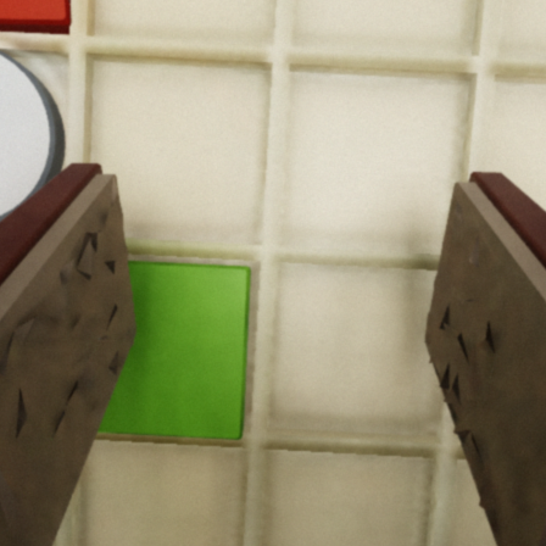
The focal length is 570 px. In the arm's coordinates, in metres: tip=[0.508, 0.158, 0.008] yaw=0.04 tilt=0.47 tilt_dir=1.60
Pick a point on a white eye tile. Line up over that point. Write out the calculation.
White eye tile: pixel (6, 139)
Where the gripper would land: (281, 261)
Offset right in the picture ≈ -0.039 m
Offset up in the picture ≈ 0.017 m
Picture right, in the arm's axes = (cos(yaw), sin(yaw)) = (cos(0.04), sin(0.04)) = (0.999, 0.040)
Picture up, in the arm's axes = (-sin(yaw), cos(yaw)) = (-0.040, 0.999)
Move = offset right × picture right + offset up × picture up = -0.039 × (0.999, 0.040) + 0.017 × (-0.040, 0.999) = (-0.040, 0.015) m
Target = tip + move = (0.508, 0.158) + (-0.040, 0.015) = (0.468, 0.173) m
Distance to move = √((-0.040)² + 0.015²) = 0.043 m
Lined up to begin with (within 0.02 m)? 0.043 ≥ 0.02, so no
